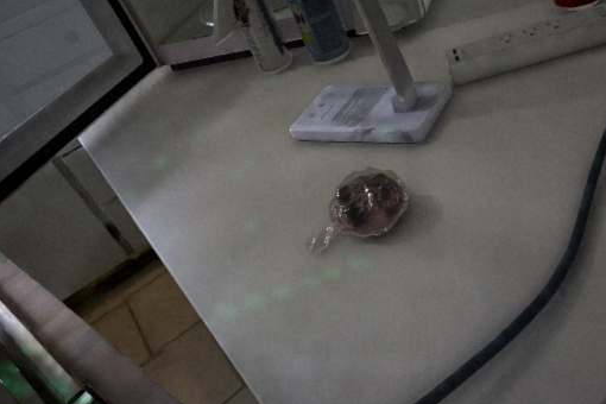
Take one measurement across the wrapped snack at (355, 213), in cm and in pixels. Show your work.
True span ≈ 5.7 cm
Endpoints: (334, 194), (380, 235)
Apparent span = √((380 - 334)² + (235 - 194)²) = 62 px
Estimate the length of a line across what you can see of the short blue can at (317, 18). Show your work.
True span ≈ 6.3 cm
Endpoints: (298, 26), (338, 10)
Apparent span = √((338 - 298)² + (26 - 10)²) = 43 px
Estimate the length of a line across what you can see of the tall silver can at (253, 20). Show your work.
True span ≈ 5.4 cm
Endpoints: (240, 26), (273, 12)
Apparent span = √((273 - 240)² + (26 - 12)²) = 36 px
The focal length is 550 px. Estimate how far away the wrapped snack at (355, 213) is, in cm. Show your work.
Depth = focal length · true span / apparent span = 550 · 5.7 / 62 = 50.6 cm
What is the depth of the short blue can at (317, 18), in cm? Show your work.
Depth = focal length · true span / apparent span = 550 · 6.3 / 43 = 80.6 cm
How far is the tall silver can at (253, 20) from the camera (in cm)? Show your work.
Depth = focal length · true span / apparent span = 550 · 5.4 / 36 = 82.5 cm
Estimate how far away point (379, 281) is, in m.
0.455
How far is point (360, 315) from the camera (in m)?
0.433
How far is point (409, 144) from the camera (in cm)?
59.9
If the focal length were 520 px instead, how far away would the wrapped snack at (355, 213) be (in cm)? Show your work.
Depth = focal length · true span / apparent span = 520 · 5.7 / 62 = 47.8 cm
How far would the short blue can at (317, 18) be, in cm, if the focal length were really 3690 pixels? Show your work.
Depth = focal length · true span / apparent span = 3690 · 6.3 / 43 = 540.6 cm
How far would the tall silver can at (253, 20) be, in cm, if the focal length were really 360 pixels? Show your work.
Depth = focal length · true span / apparent span = 360 · 5.4 / 36 = 54.0 cm
